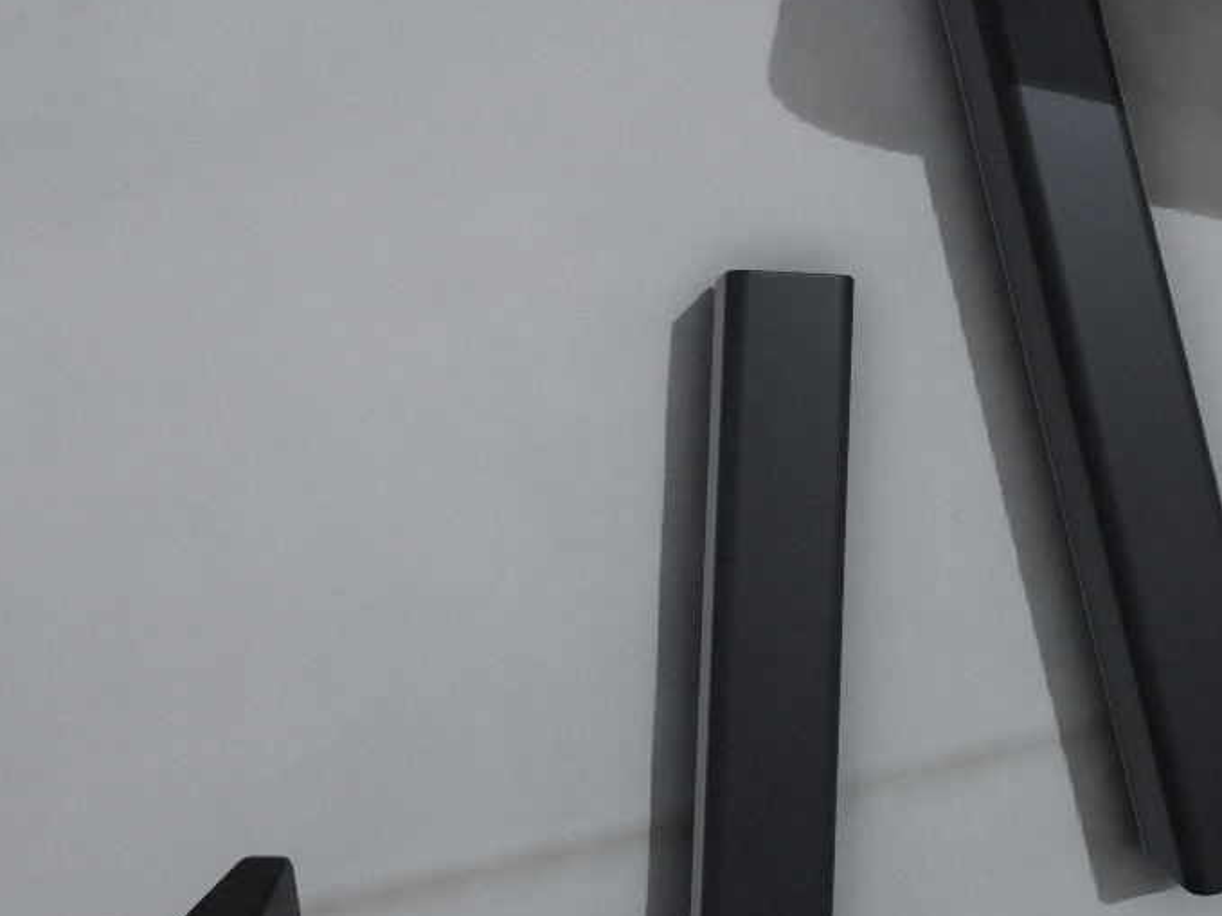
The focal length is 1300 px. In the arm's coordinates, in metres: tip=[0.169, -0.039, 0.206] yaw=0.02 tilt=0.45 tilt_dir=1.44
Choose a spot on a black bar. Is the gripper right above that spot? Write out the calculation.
Black bar: at (762, 893)
Spot straight below the gripper: (678, 635)
Offset right in the image ≈ 0.012 m
Offset up in the image ≈ -0.037 m
Image right, in the arm's axes = (cos(yaw), sin(yaw)) = (cos(0.02), sin(0.02)) = (1.000, 0.020)
Image up, in the arm's axes = (-sin(yaw), cos(yaw)) = (-0.020, 1.000)
Move = offset right × image right + offset up × image up = 0.012 × (1.000, 0.020) + (-0.037) × (-0.020, 1.000) = (0.013, -0.037) m
New position = tip + move = (0.169, -0.039) + (0.013, -0.037) = (0.182, -0.076) m
Length of the move = √(0.013² + (-0.037)²) = 0.039 m
Lined up (within 0.02 m)? 0.039 ≥ 0.02, so no
